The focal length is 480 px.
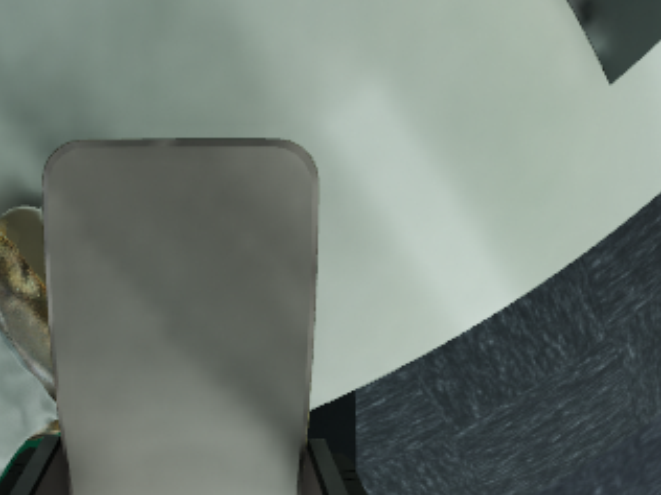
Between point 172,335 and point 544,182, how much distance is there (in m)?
0.189

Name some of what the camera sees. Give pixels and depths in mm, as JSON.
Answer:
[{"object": "smartphone", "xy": [147, 362], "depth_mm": 123}]

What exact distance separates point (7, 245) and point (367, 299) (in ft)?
0.602

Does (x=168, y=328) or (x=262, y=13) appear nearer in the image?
(x=168, y=328)

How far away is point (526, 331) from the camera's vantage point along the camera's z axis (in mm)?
1132

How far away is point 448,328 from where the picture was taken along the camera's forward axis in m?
0.254

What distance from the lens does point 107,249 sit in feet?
0.379

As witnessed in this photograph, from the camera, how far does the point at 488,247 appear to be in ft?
0.777

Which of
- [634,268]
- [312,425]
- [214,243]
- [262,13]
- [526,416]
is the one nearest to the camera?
[214,243]

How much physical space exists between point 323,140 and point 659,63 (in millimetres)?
187

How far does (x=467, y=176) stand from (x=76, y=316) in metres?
0.179

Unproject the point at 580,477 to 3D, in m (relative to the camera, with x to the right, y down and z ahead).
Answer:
(0.869, 0.765, 1.359)

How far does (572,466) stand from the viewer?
1.335 m

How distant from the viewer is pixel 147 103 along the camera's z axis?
0.207m

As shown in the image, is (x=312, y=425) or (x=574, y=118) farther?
(x=312, y=425)

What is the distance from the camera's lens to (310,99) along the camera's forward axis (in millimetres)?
209

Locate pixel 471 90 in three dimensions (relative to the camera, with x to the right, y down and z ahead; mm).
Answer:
(68, -69, 208)

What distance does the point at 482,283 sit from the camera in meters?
0.244
